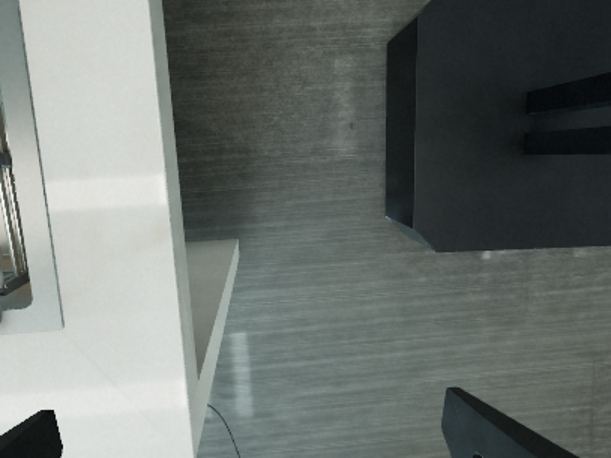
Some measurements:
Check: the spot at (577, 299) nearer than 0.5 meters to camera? No
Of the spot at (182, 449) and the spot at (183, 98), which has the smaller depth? spot at (182, 449)
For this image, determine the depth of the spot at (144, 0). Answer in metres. 0.299
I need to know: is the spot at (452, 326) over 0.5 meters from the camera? Yes
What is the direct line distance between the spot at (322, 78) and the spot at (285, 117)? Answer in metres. 0.152
